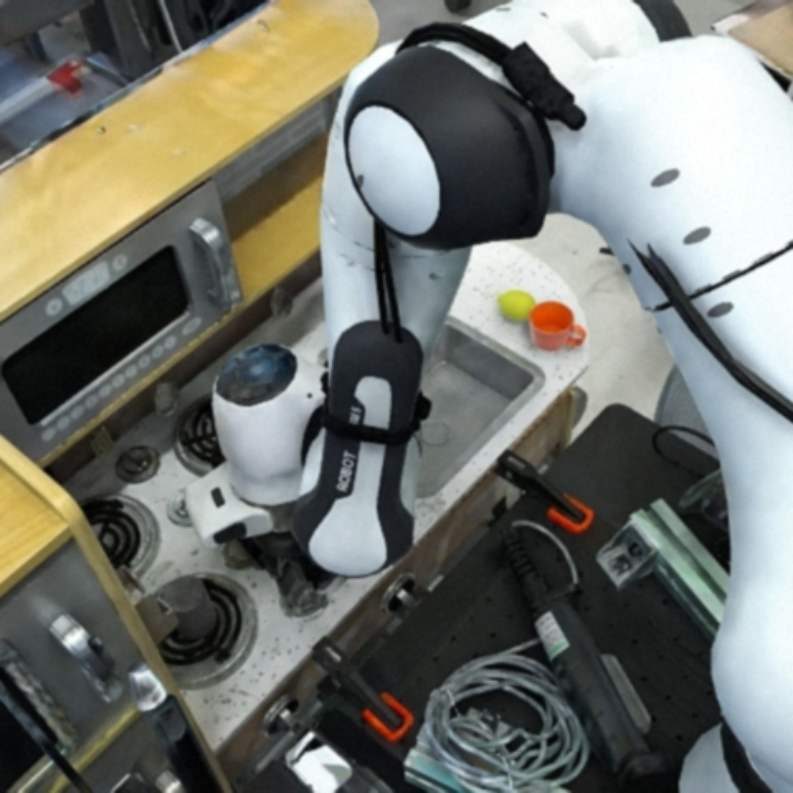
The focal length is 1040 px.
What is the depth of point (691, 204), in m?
0.46
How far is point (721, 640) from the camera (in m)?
0.50
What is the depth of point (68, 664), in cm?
78.1
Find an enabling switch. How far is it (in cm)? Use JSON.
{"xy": [598, 711], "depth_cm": 84.7}
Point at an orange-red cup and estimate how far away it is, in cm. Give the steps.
Pixel: (555, 329)
Edges: (550, 300), (561, 346)
Size in the image = √((561 − 550)² + (346 − 300)²) = 47 px
True size ≈ 6.3 cm
Depth = focal length × true size ÷ size in the image = 1040 × 6.3 ÷ 47 = 139.4 cm
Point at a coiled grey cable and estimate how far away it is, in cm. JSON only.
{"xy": [479, 777], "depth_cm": 79.4}
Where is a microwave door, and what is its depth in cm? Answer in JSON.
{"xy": [17, 382], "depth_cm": 91.6}
